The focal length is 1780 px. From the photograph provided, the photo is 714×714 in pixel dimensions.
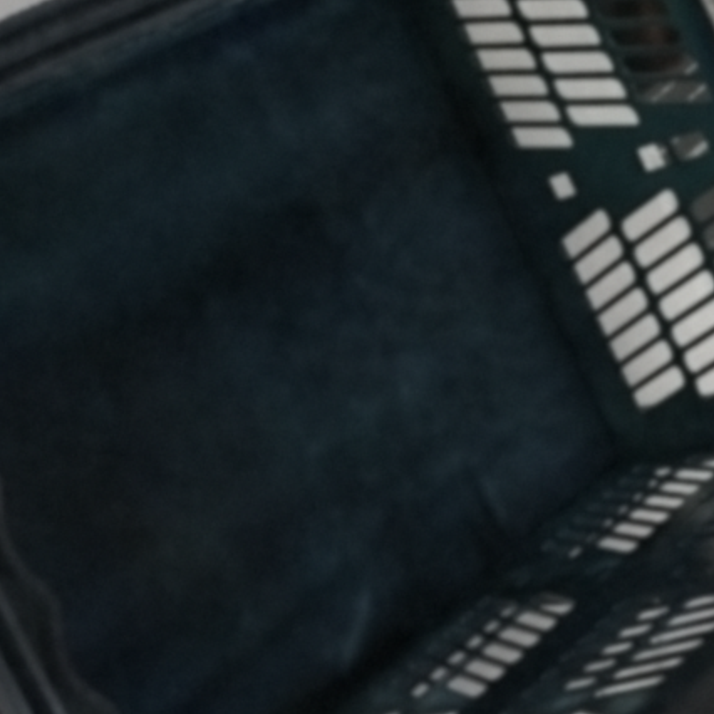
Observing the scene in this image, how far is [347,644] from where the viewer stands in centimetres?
50.3

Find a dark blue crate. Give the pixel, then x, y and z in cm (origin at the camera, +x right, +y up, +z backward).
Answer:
(252, 240), at (-2.9, 3.3, -50.2)

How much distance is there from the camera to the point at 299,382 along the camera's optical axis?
0.505 meters

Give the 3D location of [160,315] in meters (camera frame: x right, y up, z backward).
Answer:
(-0.053, 0.011, -0.480)

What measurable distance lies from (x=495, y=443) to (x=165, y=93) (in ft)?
0.491

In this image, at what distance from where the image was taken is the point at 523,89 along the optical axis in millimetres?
587

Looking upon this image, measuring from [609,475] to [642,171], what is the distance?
104 millimetres

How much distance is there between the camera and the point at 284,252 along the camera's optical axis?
1.669 ft

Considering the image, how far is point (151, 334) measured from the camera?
47.7cm

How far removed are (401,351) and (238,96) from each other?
0.090 meters

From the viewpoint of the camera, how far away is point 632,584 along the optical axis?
46.9cm

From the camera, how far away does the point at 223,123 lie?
1.647 feet

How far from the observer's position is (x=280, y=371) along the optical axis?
1.647 feet

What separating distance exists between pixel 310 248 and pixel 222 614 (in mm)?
108

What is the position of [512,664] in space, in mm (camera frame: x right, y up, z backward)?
(40, -79, -459)
